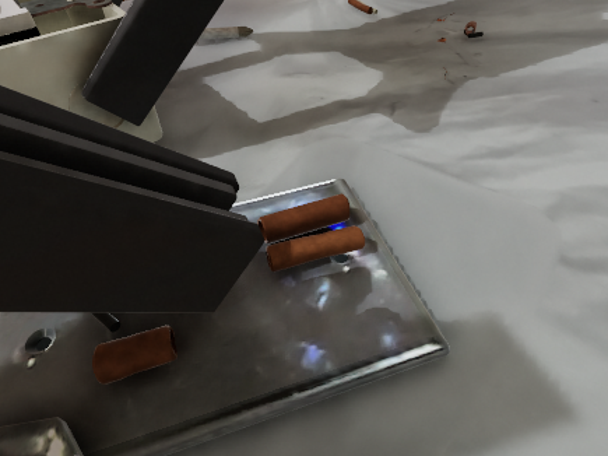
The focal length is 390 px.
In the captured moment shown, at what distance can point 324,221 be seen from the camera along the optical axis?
118mm

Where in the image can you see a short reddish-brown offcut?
(146,355)

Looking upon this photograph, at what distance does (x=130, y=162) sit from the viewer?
65 millimetres

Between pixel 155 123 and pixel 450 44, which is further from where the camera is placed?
pixel 450 44

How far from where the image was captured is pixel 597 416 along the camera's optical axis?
0.088 m

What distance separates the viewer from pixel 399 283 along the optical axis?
0.107 m

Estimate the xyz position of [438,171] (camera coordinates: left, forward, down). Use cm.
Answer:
(-5.0, 14.8, -2.1)

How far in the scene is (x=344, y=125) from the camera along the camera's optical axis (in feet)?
0.566

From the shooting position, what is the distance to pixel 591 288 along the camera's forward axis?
0.363 ft

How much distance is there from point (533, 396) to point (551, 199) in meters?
0.074

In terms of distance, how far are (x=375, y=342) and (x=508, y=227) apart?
2.54 inches

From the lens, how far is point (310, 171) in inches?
5.96

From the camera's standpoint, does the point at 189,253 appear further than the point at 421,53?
No

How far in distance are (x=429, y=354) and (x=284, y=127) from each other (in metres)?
0.114

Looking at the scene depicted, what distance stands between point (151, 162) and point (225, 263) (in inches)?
0.85

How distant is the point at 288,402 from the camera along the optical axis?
88 millimetres

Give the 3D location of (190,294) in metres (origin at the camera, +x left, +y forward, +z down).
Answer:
(0.021, 0.071, 0.012)
